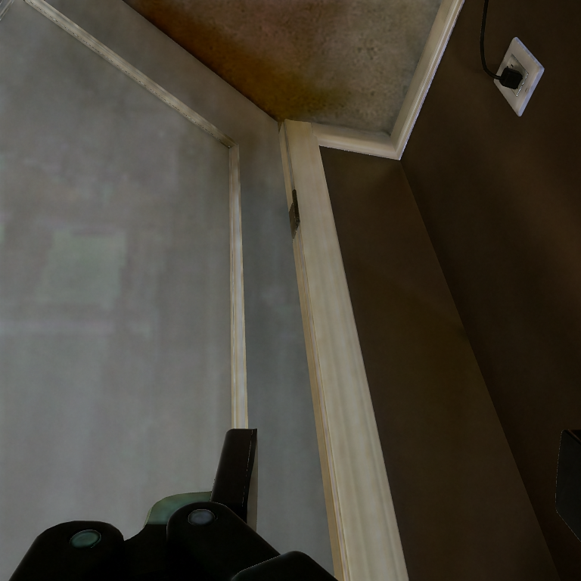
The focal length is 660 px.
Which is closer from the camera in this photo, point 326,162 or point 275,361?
point 275,361

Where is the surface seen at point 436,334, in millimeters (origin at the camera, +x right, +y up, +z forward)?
(206, -63, 941)

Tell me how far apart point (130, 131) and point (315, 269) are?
325 millimetres

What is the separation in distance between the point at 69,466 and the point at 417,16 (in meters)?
1.02

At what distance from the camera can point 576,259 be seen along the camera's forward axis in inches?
29.01

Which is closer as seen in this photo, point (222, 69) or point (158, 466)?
point (158, 466)

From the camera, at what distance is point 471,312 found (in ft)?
3.12

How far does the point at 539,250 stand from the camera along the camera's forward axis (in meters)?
0.81

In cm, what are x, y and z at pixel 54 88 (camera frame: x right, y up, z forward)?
(-29.9, 25.6, 84.4)

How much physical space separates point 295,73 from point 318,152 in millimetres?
160

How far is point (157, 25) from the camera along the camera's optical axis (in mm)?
1182

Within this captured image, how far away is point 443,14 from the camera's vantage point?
117.8 cm

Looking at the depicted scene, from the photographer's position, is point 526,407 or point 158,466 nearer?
point 158,466

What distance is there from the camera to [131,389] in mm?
616

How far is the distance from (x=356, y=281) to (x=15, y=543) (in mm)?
635

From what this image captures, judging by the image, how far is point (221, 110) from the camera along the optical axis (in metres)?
1.15

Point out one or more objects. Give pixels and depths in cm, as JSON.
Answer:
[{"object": "black plug", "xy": [507, 80], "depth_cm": 88.6}, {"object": "wall socket", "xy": [531, 79], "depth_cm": 86.8}]

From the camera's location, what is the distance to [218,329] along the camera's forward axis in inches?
30.35
